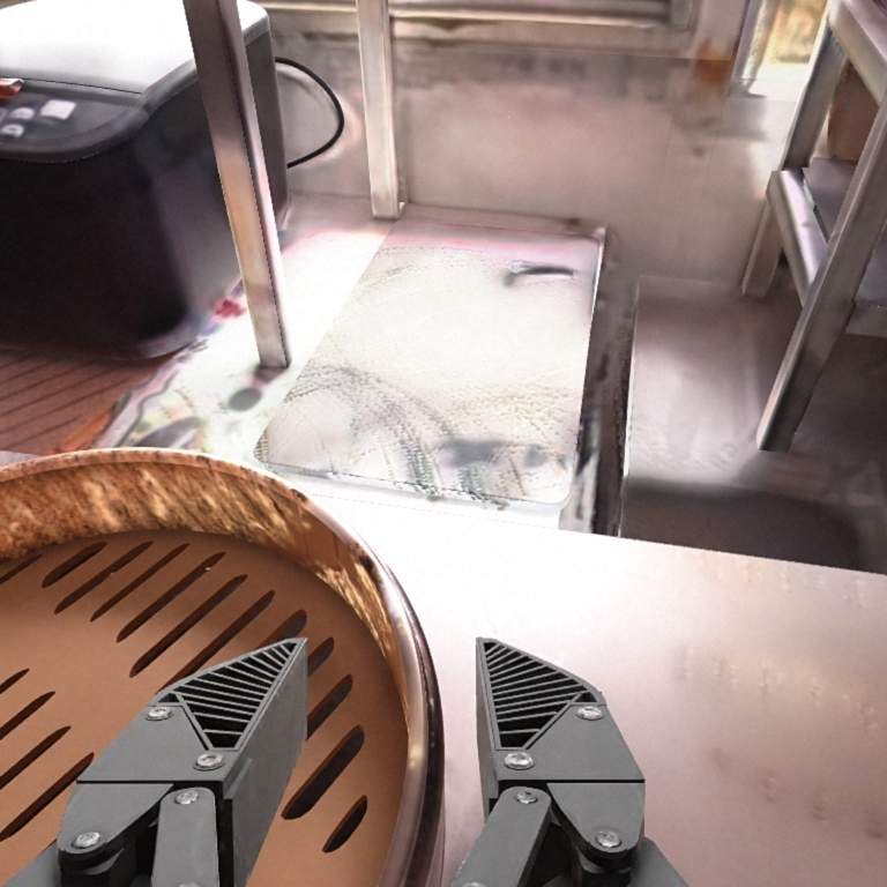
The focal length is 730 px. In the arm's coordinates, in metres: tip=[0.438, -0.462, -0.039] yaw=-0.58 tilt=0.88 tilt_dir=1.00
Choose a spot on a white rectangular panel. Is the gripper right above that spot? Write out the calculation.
White rectangular panel: at (501, 366)
Going straight down, the gripper lands at: (420, 773)
Error right in the image ≈ 0.055 m
Error up in the image ≈ 0.396 m
Image right, in the arm's axes = (cos(yaw), sin(yaw)) = (cos(-0.58), sin(-0.58)) = (0.836, -0.548)
Image up, in the arm's axes = (-sin(yaw), cos(yaw)) = (0.548, 0.836)
Move = error right × image right + error up × image up = 0.055 × (0.836, -0.548) + 0.396 × (0.548, 0.836) = (0.263, 0.301) m
Target = tip + move = (0.438, -0.462) + (0.263, 0.301) = (0.701, -0.161) m
Length of the move = √(0.263² + 0.301²) = 0.400 m
Lined up (within 0.02 m)? 0.400 ≥ 0.02, so no
